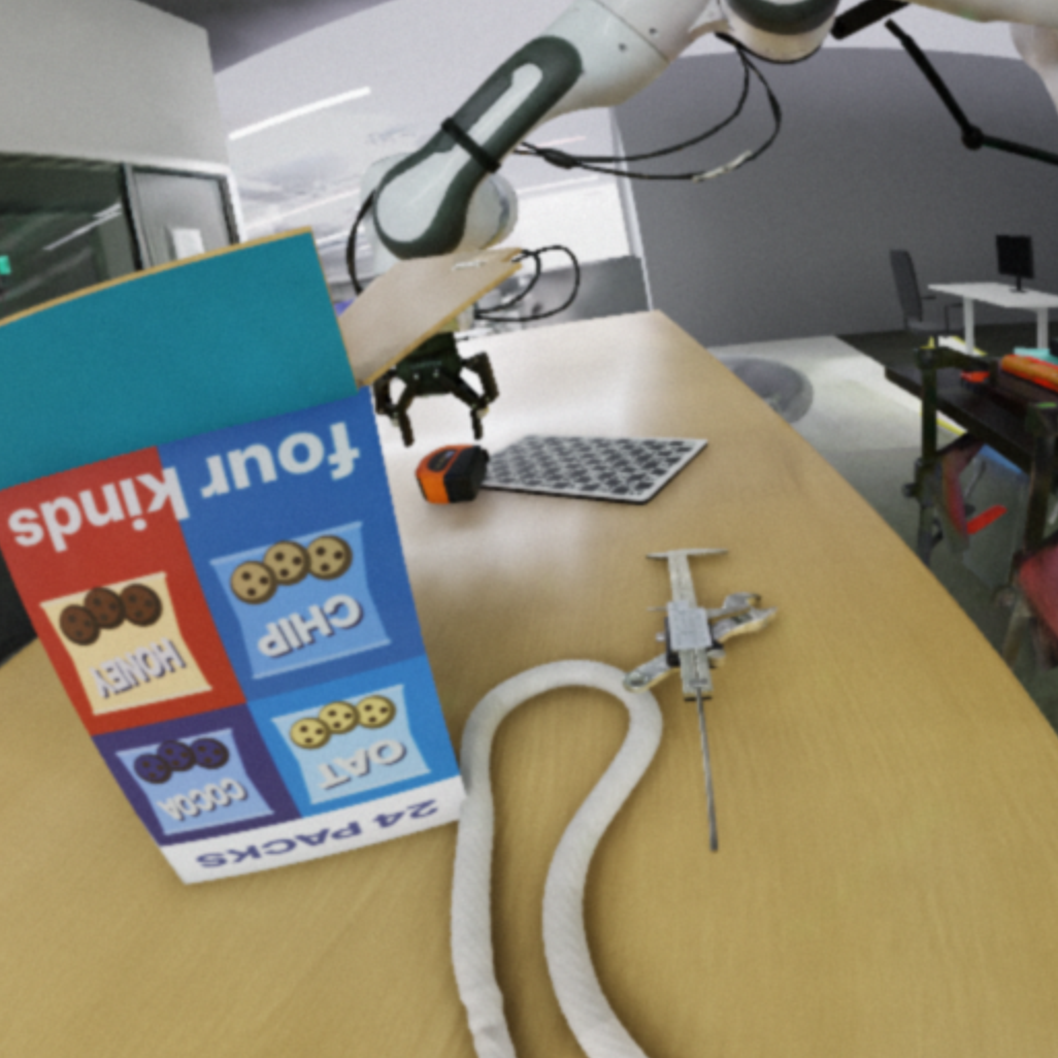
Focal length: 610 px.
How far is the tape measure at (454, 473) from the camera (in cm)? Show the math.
True size ≈ 9.0 cm
Endpoints: (415, 473), (486, 473)
Size in the image = 486 - 415 = 71 px
Depth = focal length · true size / size in the image = 610 · 9.0 / 71 = 77.3 cm
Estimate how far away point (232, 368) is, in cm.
18.4
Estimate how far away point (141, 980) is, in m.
0.200
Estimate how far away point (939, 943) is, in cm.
14.3
